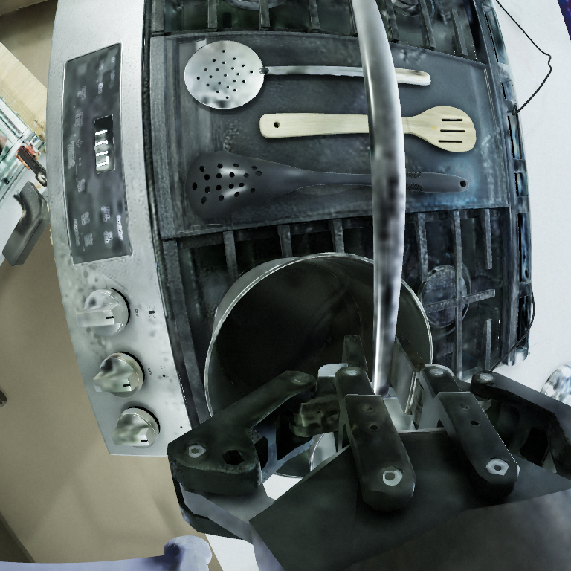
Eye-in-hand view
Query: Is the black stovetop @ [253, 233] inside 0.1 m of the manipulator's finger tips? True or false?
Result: false
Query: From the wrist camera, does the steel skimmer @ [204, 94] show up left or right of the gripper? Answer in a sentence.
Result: Pretty sure it's left.
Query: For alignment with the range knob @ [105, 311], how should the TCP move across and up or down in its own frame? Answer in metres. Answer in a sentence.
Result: In the end effector's frame, pointing the fingers straight at the range knob @ [105, 311] calls for a shift of 0.237 m left and 0.027 m down.
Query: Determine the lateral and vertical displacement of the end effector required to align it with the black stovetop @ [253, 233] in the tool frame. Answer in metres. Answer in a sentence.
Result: The sideways and vertical offset from the gripper's axis to the black stovetop @ [253, 233] is 0.095 m left and 0.038 m up.
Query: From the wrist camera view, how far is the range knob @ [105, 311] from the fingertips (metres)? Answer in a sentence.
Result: The range knob @ [105, 311] is 0.277 m away.
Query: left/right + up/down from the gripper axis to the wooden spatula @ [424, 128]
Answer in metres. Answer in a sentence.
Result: The gripper should go 0.112 m right and 0.172 m up.
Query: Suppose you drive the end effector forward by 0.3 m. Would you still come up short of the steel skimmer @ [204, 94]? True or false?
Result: false
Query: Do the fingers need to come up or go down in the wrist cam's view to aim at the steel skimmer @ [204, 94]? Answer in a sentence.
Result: Camera frame says up.
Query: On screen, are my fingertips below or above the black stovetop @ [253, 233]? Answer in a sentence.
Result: In the picture, the fingertips are below the black stovetop @ [253, 233].
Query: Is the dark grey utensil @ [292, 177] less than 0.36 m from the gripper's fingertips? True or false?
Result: true
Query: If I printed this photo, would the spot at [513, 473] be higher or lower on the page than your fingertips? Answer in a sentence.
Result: The spot at [513, 473] is lower in the photo.
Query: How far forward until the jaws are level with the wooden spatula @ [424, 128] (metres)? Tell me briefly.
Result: Around 0.283 m forward.
